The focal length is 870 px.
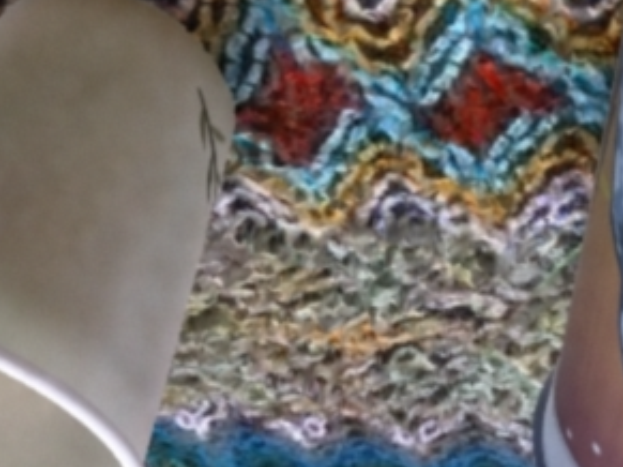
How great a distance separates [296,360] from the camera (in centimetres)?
25.6

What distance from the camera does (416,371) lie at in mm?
251

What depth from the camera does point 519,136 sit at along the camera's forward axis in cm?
17.8

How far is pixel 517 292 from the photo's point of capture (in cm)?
21.5

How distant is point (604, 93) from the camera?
0.548ft

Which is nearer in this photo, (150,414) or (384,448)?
(150,414)

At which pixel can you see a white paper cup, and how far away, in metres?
(48,341), 0.122 metres

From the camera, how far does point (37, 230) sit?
0.429 ft

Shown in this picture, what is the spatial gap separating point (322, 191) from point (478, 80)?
0.162 feet

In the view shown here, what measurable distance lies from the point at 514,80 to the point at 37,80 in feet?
0.288

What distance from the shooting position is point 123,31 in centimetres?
16.8

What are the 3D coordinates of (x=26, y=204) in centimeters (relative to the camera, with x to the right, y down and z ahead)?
(-4.2, -0.4, 13.3)

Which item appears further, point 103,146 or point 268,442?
point 268,442

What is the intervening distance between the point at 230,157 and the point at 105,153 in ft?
0.180

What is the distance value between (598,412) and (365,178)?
0.077m

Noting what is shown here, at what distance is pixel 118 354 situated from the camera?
0.434 feet

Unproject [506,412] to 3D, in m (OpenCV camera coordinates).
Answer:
(0.060, 0.055, 0.259)

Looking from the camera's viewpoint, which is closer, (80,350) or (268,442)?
(80,350)
